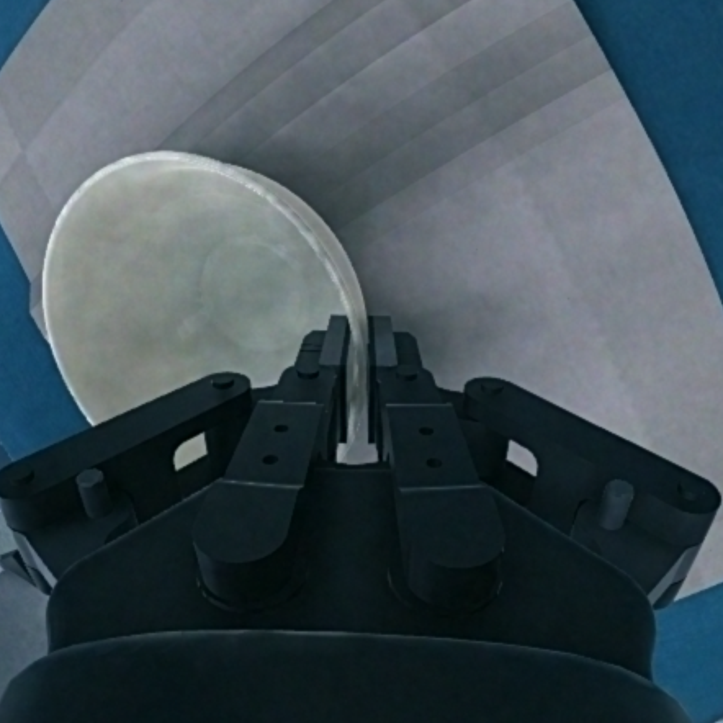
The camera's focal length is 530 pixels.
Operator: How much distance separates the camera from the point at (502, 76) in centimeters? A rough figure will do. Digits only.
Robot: 16
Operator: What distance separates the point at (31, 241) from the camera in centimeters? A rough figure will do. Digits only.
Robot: 25
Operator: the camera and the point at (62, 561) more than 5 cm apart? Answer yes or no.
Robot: yes
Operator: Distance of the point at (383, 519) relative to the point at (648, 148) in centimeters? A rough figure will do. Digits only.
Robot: 16
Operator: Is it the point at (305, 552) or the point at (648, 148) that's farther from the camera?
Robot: point at (648, 148)
